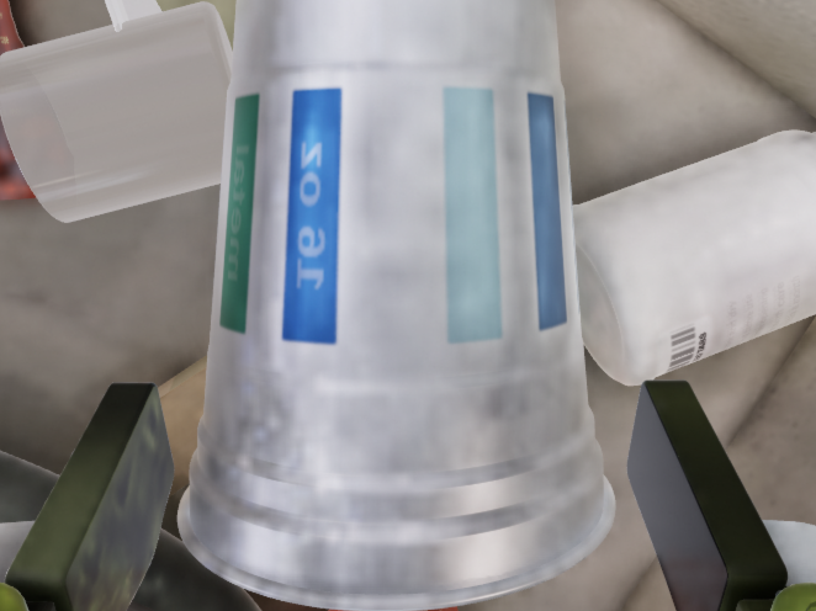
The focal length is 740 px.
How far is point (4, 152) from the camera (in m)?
0.197
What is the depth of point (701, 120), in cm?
23.6
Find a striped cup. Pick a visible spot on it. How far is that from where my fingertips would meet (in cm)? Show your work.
Where the fingertips would meet: at (403, 385), depth ≈ 13.4 cm
Striped cup: at (430, 414), depth ≈ 12.9 cm
Forward = object depth − fingertip depth = 12.9 − 13.4 = -0.5 cm
Right of the fingertips ≈ 0.5 cm
Down from the fingertips ≈ 0.4 cm
Total distance = √(forward² + right² + down²) = √((-0.5)² + 0.5² + 0.4²) = 0.8 cm
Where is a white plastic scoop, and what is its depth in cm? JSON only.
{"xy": [96, 121], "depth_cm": 16.4}
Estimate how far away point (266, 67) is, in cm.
13.9
